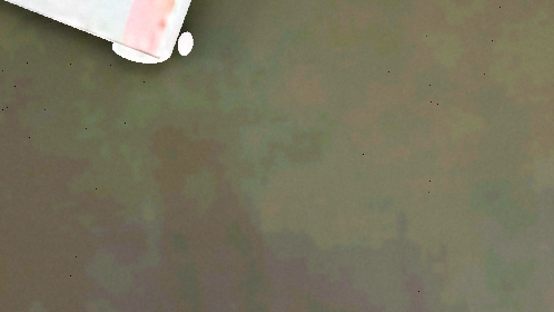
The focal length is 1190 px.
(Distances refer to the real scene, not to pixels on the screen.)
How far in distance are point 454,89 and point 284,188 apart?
0.055 meters

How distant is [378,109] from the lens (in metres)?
0.335

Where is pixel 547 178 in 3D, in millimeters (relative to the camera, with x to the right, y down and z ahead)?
(76, 6, 335)

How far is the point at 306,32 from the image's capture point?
33.4cm

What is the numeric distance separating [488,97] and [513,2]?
26 millimetres

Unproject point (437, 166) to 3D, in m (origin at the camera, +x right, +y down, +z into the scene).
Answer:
(0.045, 0.003, 0.336)

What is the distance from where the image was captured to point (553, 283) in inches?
13.32

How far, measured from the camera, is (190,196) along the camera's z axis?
34.1 cm

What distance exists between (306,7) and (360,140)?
0.040m

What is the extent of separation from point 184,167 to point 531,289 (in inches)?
4.12

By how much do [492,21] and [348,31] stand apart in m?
0.039

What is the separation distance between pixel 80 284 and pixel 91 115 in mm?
50

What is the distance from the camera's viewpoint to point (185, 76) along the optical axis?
0.337 m

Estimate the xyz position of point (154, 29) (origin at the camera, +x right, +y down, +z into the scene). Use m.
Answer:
(-0.033, -0.034, 0.318)

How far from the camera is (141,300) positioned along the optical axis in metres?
0.345

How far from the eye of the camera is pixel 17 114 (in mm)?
341

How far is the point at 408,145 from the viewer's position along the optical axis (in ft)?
1.102

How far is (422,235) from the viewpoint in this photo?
339 millimetres
